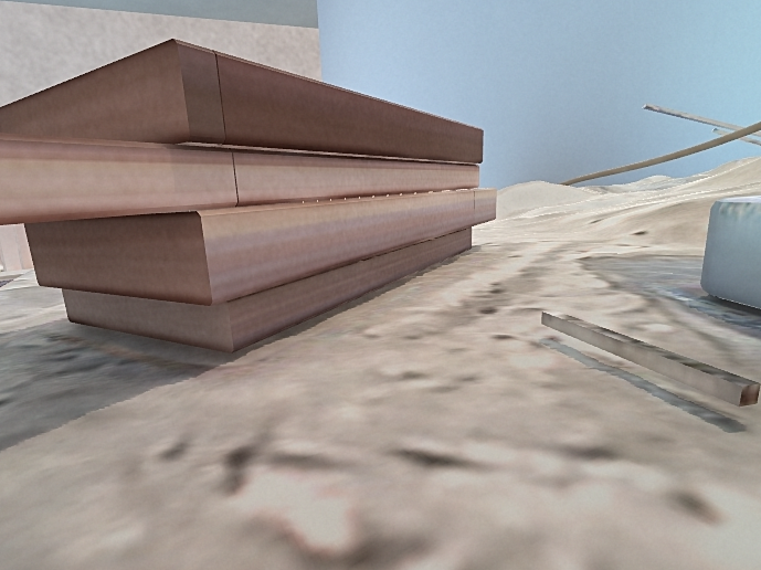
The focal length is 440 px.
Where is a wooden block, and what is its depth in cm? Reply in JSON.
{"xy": [125, 178], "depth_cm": 7.3}
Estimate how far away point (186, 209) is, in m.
0.084
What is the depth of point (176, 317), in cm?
10.9
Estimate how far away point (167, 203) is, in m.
0.080
